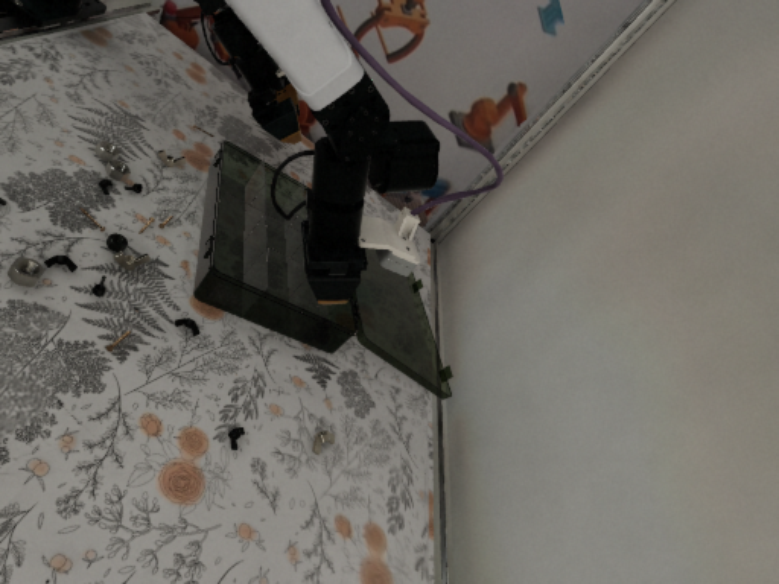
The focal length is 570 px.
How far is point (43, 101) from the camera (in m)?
0.679
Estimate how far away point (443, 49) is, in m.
1.137
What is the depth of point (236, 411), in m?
0.551
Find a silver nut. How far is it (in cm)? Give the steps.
Pixel: (23, 277)
Edge pixels: (15, 261), (36, 282)
Apparent size = sqrt((36 - 15)**2 + (282 - 261)**2) = 30 px
Actual size ~ 2.4 cm
Distance = focal length * actual size / apparent size = 570 * 2.4 / 30 = 45.6 cm
